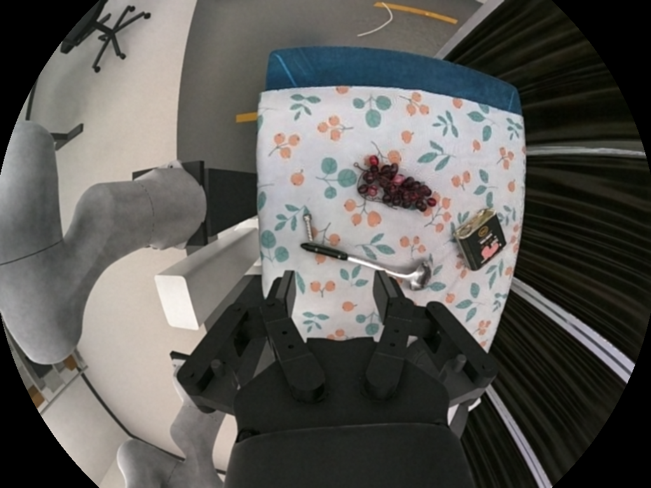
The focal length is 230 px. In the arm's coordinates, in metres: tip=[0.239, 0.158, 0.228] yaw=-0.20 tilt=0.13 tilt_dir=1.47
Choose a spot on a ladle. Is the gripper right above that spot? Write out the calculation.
Ladle: pixel (419, 277)
Going straight down, the gripper lands at: (331, 222)
Error right in the image ~ 0.165 m
Error up in the image ~ -0.093 m
Image right, in the arm's axes = (cos(yaw), sin(yaw)) = (cos(-0.20), sin(-0.20)) = (0.980, -0.199)
Image up, in the arm's axes = (-sin(yaw), cos(yaw)) = (0.199, 0.980)
Move = error right * image right + error up * image up = 0.165 * (0.980, -0.199) + (-0.093) * (0.199, 0.980) = (0.143, -0.124) m
New position = tip + move = (0.239, 0.158) + (0.143, -0.124) = (0.382, 0.034) m
Length of the move = sqrt(0.143**2 + (-0.124)**2) = 0.189 m
Lined up (within 0.02 m)? 0.189 >= 0.02, so no
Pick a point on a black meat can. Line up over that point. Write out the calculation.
Black meat can: pixel (484, 247)
Going straight down, the gripper lands at: (331, 222)
Error right in the image ~ 0.309 m
Error up in the image ~ -0.035 m
Image right, in the arm's axes = (cos(yaw), sin(yaw)) = (cos(-0.20), sin(-0.20)) = (0.980, -0.199)
Image up, in the arm's axes = (-sin(yaw), cos(yaw)) = (0.199, 0.980)
Move = error right * image right + error up * image up = 0.309 * (0.980, -0.199) + (-0.035) * (0.199, 0.980) = (0.296, -0.096) m
New position = tip + move = (0.239, 0.158) + (0.296, -0.096) = (0.535, 0.062) m
Length of the move = sqrt(0.296**2 + (-0.096)**2) = 0.311 m
Lined up already (within 0.02 m)? 0.311 >= 0.02, so no
